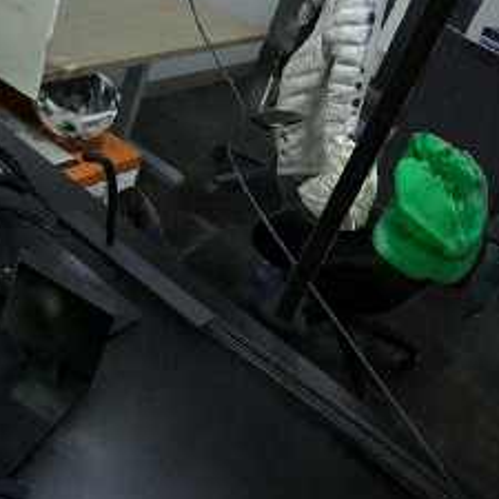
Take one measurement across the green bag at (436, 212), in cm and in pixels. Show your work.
Real span ≈ 37.2 cm
Edge pixels: (413, 279), (458, 150)
Apparent span = sqrt((458 - 413)^2 + (279 - 150)^2) = 137 px
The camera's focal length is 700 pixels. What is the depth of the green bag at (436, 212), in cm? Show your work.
Distance = focal length * real span / apparent span = 700 * 37.2 / 137 = 190.1 cm
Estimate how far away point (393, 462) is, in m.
0.729
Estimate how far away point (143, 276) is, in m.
0.867
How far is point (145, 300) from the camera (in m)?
0.853
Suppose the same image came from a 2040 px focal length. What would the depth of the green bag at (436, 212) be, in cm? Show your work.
Distance = focal length * real span / apparent span = 2040 * 37.2 / 137 = 553.9 cm
